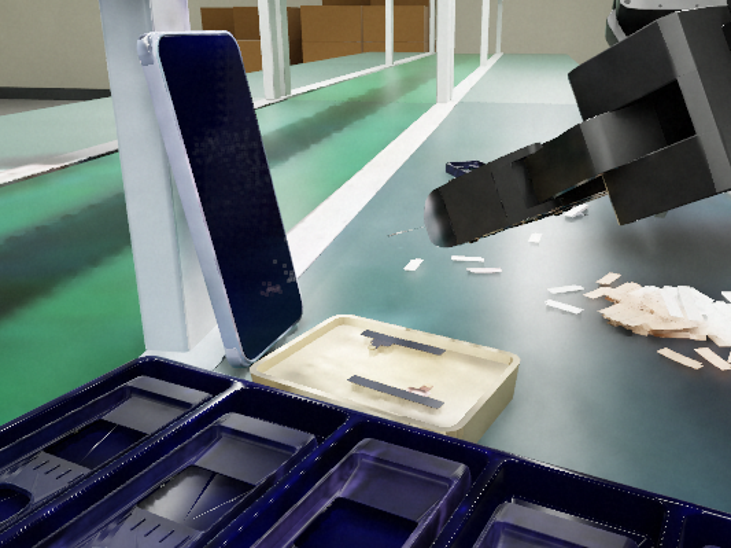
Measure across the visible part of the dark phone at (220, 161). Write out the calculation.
Physical span ≈ 15.2 cm
Edges: (182, 31), (274, 344)
Span in the image = √((274 - 182)² + (344 - 31)²) = 326 px
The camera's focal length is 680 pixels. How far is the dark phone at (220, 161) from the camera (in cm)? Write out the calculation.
Depth = focal length · physical span / span in the image = 680 · 15.2 / 326 = 31.7 cm
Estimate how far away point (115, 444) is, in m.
0.26
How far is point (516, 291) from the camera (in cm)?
42.6
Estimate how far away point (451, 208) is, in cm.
29.2
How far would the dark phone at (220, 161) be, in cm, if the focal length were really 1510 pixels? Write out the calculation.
Depth = focal length · physical span / span in the image = 1510 · 15.2 / 326 = 70.4 cm
